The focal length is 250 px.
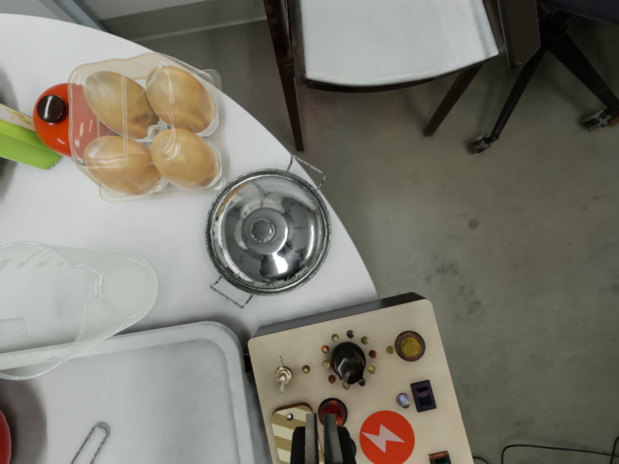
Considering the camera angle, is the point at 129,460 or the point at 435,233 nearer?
the point at 129,460

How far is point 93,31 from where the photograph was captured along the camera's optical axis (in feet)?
0.83

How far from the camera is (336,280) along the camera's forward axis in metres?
0.23

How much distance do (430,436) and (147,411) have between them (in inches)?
9.43

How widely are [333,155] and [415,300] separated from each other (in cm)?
86.1

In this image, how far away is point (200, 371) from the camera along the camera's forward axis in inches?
8.83

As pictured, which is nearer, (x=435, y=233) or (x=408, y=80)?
(x=408, y=80)

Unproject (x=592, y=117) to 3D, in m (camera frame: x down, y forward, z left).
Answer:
(-0.411, 0.898, -1.016)

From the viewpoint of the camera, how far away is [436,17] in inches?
22.65

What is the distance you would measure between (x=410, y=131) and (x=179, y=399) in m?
1.05

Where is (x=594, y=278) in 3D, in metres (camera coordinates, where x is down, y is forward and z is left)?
(0.169, 0.912, -1.039)

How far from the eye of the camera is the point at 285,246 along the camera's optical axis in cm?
18.7

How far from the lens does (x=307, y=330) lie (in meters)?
0.20

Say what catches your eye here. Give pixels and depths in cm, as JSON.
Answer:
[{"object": "office chair", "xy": [558, 44], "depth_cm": 81.4}, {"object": "steel pot", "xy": [221, 273], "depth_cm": 19.5}]

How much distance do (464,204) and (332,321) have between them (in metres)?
0.96

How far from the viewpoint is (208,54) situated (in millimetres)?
1028

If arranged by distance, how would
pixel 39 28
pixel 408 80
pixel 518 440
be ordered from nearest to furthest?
pixel 39 28, pixel 408 80, pixel 518 440

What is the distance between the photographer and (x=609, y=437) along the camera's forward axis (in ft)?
2.89
